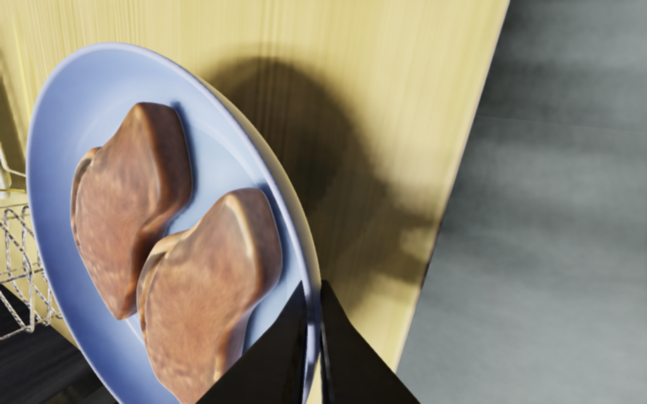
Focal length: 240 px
<question>Approach-axis distance from fingertips to the metal cutlery basket near x=26, y=259, please. [m] Just the number.</question>
<answer>0.074</answer>
<question>Which way is the metal cutlery basket near x=26, y=259 from the fingertips, left or right, and how far in m?</question>
<answer>left by 0.222</answer>
